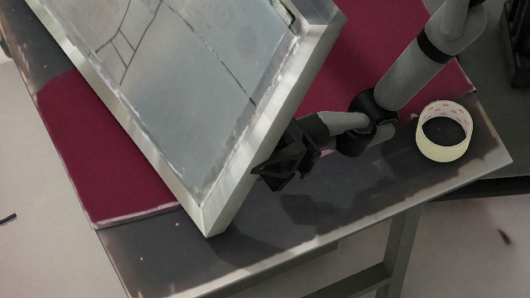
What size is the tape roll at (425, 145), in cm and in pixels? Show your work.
Physical size ≈ 9.7 cm
Edge pixels: (436, 161), (451, 101)
Apparent size = √((451 − 436)² + (161 − 101)²) = 62 px
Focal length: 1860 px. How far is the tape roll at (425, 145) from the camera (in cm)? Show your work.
Depth = focal length × physical size / apparent size = 1860 × 9.7 / 62 = 291.0 cm
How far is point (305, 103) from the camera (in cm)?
296.1
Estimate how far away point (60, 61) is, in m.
2.986
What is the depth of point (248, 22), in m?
2.619
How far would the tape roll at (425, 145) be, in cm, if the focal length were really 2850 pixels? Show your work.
Depth = focal length × physical size / apparent size = 2850 × 9.7 / 62 = 445.9 cm
